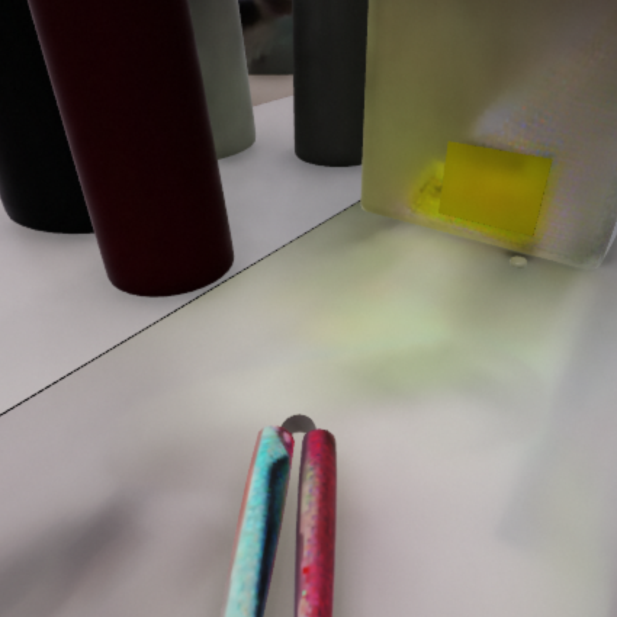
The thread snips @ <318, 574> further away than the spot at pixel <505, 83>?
no
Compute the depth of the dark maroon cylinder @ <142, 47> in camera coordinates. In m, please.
It's about 0.160 m away.
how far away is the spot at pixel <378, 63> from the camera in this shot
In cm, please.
The camera is 22.7 cm from the spot at pixel <378, 63>.
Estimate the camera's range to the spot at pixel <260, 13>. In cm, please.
I'd estimate 59.4 cm.
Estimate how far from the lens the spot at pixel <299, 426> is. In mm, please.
Its depth is about 138 mm.
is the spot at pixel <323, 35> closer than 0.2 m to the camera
no
